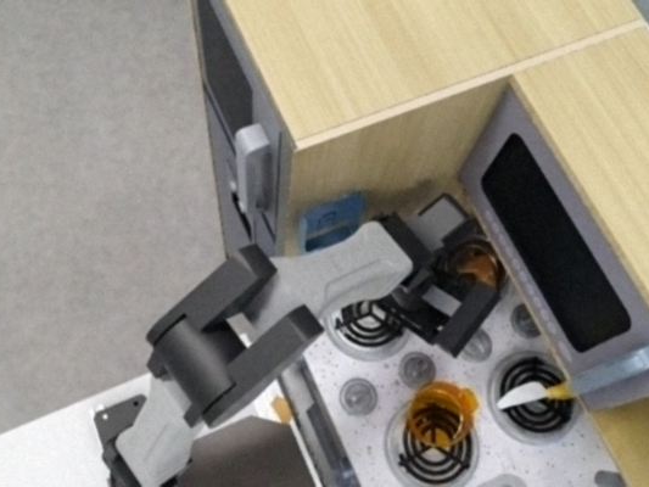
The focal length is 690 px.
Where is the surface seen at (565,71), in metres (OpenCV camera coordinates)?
(0.230, -0.164, 0.659)

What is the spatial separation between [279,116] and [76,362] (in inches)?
44.56

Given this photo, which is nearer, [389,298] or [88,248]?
[389,298]

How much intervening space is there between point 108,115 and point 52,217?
0.310 m

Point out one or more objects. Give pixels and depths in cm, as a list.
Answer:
- microwave door (540, 203): 70.8 cm
- toy food (486, 275): 101.9 cm
- freezer door (258, 139): 68.5 cm
- white utensil (533, 387): 98.2 cm
- orange pot (445, 419): 95.7 cm

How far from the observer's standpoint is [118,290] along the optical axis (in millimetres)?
1623

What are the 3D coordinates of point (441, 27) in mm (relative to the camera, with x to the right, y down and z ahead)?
(113, -208, 665)

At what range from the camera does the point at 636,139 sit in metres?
0.638

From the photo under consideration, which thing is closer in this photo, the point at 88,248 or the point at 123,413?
the point at 123,413

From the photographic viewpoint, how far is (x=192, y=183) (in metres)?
1.738

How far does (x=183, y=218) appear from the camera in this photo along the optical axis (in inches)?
67.00

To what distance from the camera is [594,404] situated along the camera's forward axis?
741mm

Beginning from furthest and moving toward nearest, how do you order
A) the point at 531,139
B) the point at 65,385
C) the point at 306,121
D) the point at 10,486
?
the point at 65,385 > the point at 10,486 > the point at 531,139 > the point at 306,121

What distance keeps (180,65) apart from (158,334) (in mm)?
1450

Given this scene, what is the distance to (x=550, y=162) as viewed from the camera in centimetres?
65.1

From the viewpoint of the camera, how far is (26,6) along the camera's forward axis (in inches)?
74.25

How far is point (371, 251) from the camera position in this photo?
25.57 inches

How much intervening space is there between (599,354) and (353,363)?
1.267 feet
